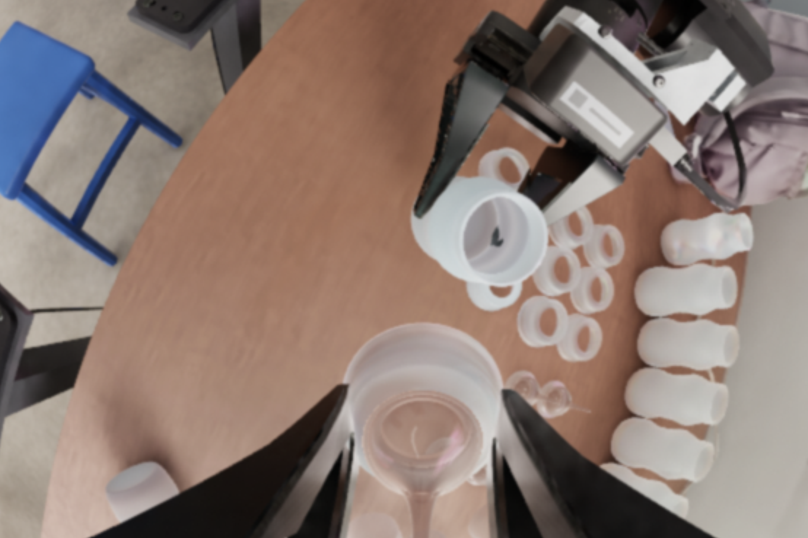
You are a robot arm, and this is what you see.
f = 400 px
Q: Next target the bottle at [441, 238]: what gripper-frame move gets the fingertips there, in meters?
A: Right by 0.007 meters, up by 0.013 meters, forward by 0.087 meters.
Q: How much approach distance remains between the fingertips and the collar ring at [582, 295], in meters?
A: 0.221 meters.
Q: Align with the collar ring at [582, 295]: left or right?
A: Right.
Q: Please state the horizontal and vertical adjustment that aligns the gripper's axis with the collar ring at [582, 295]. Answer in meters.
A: Right by 0.140 meters, down by 0.090 meters.
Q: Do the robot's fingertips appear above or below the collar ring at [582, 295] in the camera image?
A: Below.
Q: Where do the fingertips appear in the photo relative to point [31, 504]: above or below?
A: Above.
